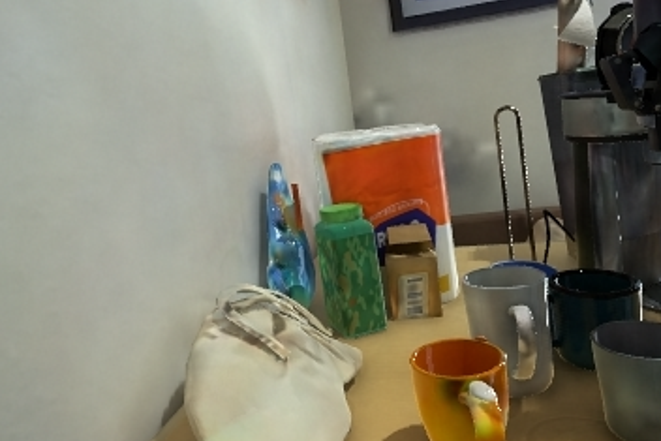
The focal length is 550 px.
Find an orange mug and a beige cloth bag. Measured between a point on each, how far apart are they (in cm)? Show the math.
Orange mug: at (466, 387), depth ≈ 47.1 cm
Beige cloth bag: at (267, 380), depth ≈ 54.7 cm
Offset in the image plane ≈ 17.8 cm
Depth offset = 54.7 - 47.1 = 7.6 cm
Distance = √(offset in the image plane² + depth offset²) = √(17.8² + 7.6²) = 19.4 cm
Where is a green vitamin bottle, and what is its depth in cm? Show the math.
Location: (344, 269)
Edge pixels: (343, 223), (359, 335)
Size in the image = √((359 - 343)² + (335 - 223)²) = 113 px
Real size ≈ 17.0 cm
Distance = focal length · real size / size in the image = 550 · 17.0 / 113 = 82.7 cm
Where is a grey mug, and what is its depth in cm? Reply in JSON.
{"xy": [652, 353], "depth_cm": 54.1}
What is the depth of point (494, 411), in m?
0.44
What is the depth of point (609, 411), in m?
0.51
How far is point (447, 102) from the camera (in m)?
1.97
